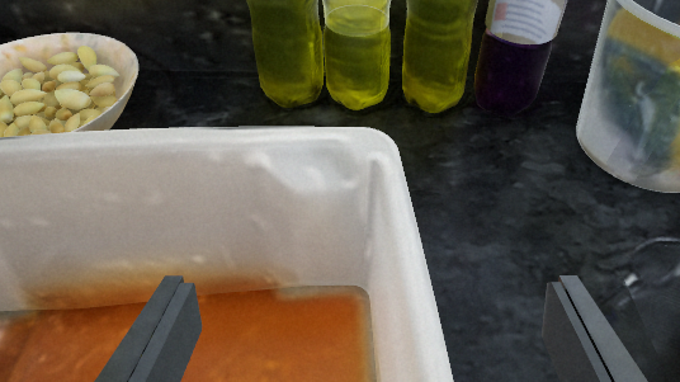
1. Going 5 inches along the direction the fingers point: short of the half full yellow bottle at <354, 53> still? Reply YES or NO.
YES
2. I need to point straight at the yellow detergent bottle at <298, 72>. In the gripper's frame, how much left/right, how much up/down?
Go 6.4 centimetres left and 4.3 centimetres down.
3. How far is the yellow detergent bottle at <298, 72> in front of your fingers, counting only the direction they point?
32.9 centimetres along the approach axis.
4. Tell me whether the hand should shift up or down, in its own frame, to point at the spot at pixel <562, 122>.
In the gripper frame, pointing straight at the spot at pixel <562, 122> requires the gripper to move down.
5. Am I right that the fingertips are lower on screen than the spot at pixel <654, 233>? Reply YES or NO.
YES.
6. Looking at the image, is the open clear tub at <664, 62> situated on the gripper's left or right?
It's right for the open clear tub at <664, 62>.
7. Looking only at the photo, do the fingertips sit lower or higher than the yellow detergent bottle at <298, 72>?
The fingertips are lower in the photo.
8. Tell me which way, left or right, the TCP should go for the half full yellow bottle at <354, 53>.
Going by the photo, left.
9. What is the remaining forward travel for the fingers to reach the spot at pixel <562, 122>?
It's 33.8 centimetres.
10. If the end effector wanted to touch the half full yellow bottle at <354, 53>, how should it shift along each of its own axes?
You'd move 1.4 centimetres left, 2.3 centimetres down and 31.9 centimetres forward.
